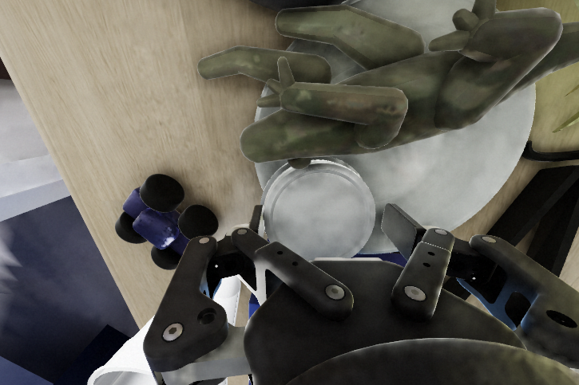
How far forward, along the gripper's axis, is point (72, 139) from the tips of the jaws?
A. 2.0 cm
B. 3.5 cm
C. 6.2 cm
B

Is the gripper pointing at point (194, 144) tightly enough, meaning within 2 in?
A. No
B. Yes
A

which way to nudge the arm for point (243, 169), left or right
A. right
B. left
B

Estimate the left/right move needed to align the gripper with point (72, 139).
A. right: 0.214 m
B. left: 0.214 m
B

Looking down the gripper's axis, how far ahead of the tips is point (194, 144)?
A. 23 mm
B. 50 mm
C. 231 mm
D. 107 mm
A

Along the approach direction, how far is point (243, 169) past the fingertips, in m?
0.019 m

